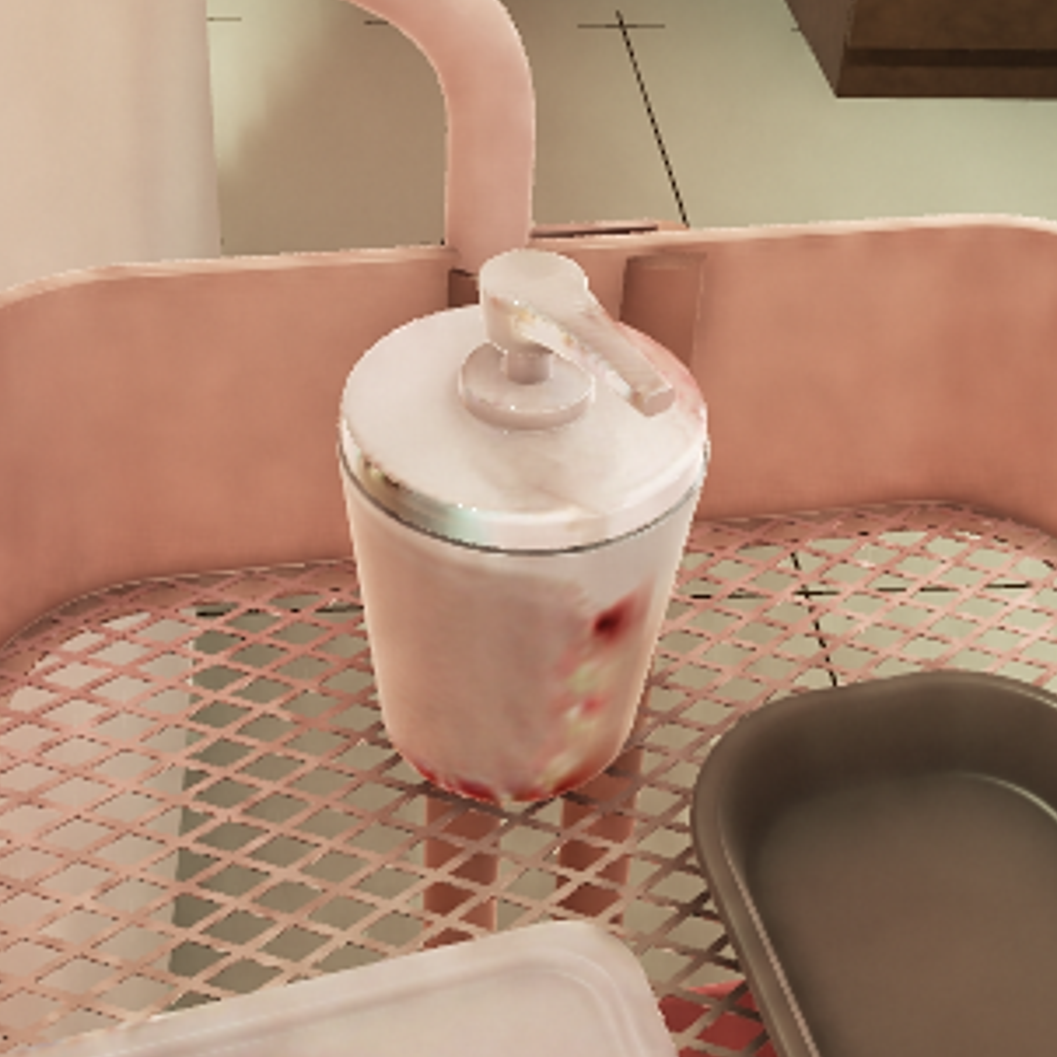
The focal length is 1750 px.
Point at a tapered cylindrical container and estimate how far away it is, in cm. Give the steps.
Pixel: (484, 698)
Opposite edges: (364, 610), (661, 624)
Apparent size = sqrt((661 - 364)**2 + (624 - 610)**2) = 297 px
Actual size ~ 6.2 cm
Distance = focal length * actual size / apparent size = 1750 * 6.2 / 297 = 36.5 cm
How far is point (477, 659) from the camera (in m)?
0.352
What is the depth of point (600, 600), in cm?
34.5
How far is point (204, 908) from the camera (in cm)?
119.3
